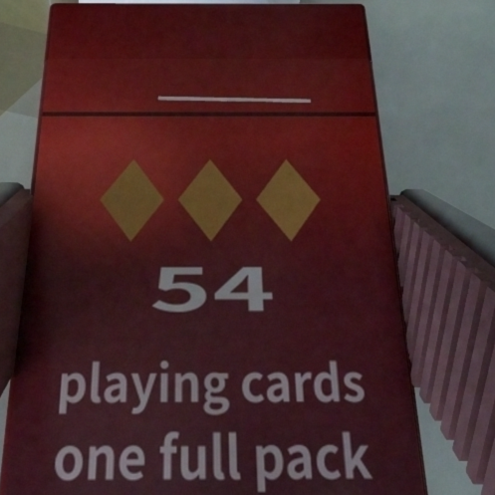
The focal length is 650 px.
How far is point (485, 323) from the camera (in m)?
0.065
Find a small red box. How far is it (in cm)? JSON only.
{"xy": [256, 375], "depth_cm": 8.7}
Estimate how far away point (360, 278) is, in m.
0.092
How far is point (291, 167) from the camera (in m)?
0.099
